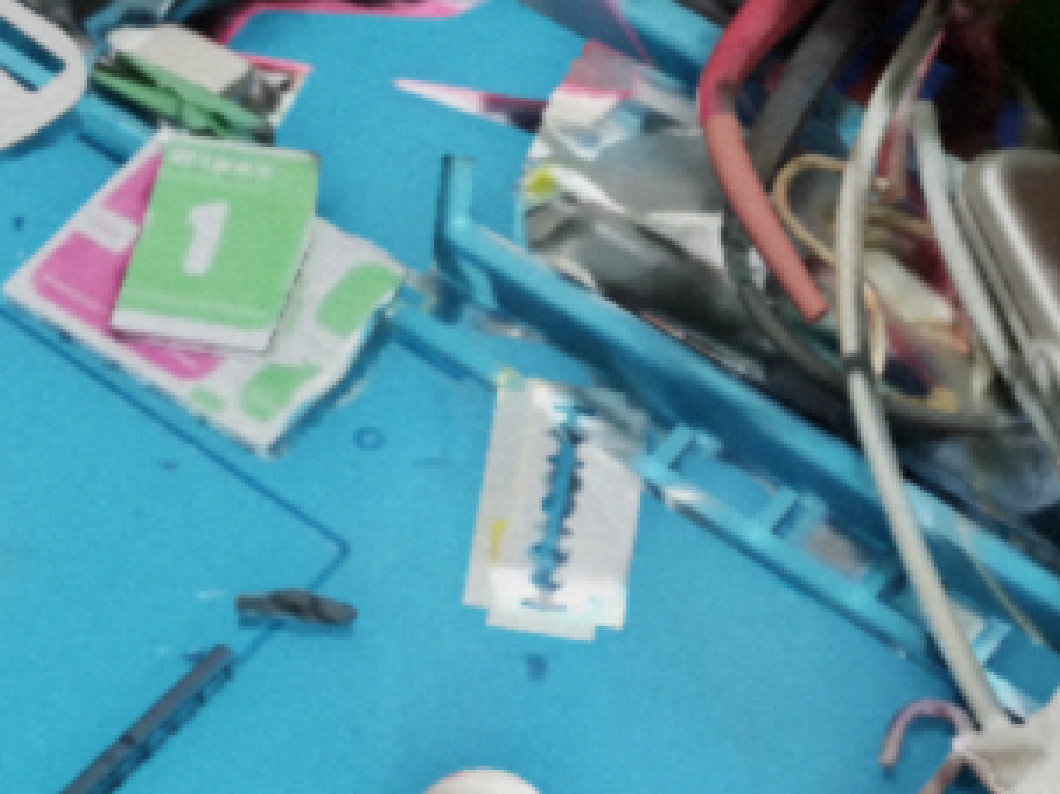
Operator: For my lab report, what is the width of the wipe sachet @ column 180, row 285 (inches)? Tell me briefly.
Robot: roughly 1.0 inches
Operator: The wipe sachet @ column 180, row 285 is how far from the camera (inches)? Tell me briefly.
Robot: About 15.6 inches.
